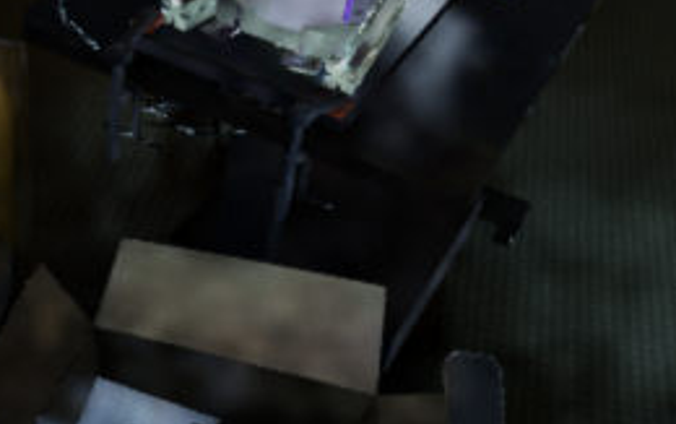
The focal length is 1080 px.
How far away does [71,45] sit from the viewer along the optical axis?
4.346ft

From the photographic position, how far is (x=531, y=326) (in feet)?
7.188

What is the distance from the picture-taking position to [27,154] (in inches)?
59.76

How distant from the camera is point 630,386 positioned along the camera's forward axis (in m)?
2.107

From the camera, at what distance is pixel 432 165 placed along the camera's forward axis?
125.0cm

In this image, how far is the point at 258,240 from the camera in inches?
60.83

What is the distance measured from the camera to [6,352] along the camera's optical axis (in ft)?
3.395

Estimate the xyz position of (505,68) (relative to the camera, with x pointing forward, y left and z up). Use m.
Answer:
(1.446, -0.214, 0.182)

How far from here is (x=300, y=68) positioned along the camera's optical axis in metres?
1.315

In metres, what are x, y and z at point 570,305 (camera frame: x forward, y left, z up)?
(2.262, -0.477, -0.196)

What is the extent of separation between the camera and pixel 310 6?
51.95 inches
